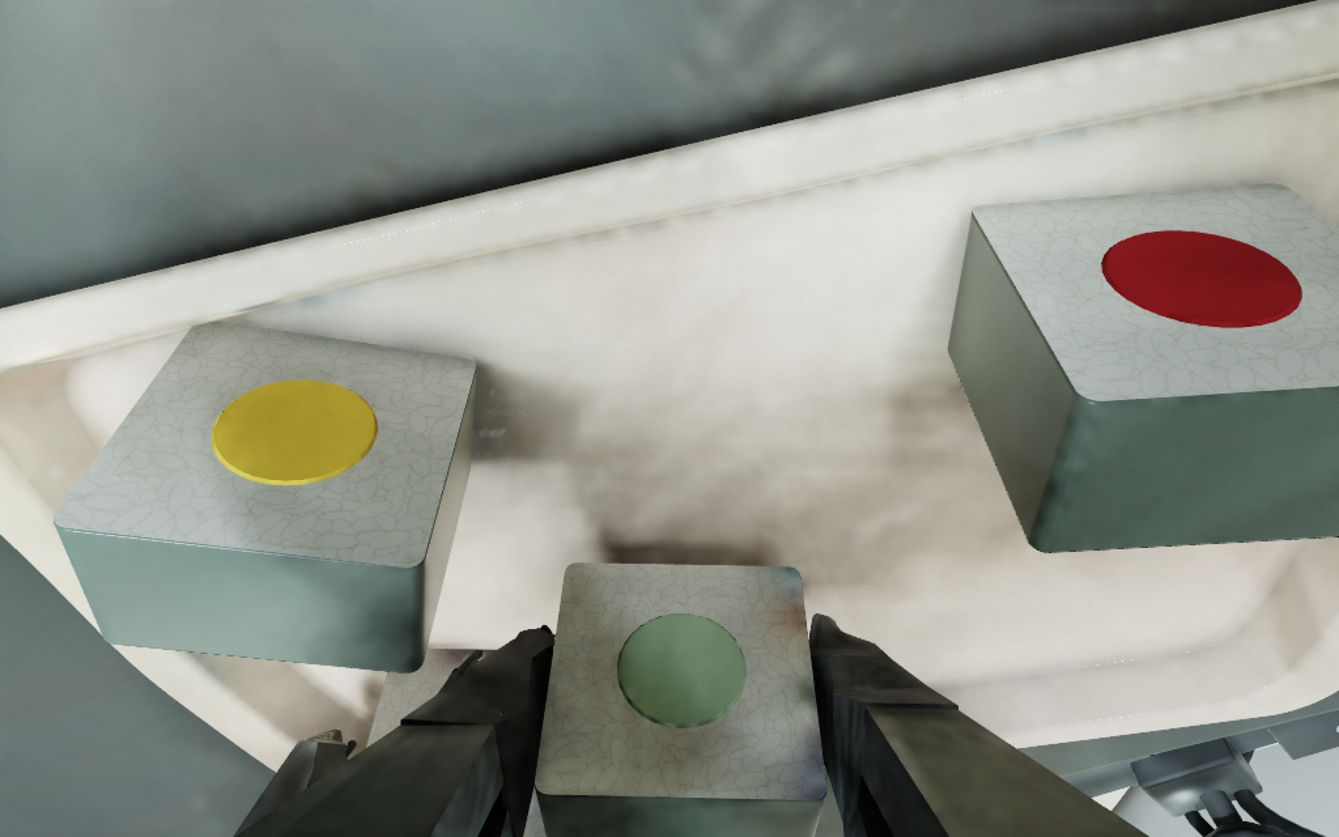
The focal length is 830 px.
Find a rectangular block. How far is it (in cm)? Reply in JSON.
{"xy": [228, 464], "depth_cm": 9.4}
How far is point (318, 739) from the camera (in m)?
0.158
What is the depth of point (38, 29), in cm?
9.0
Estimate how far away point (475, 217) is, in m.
0.091
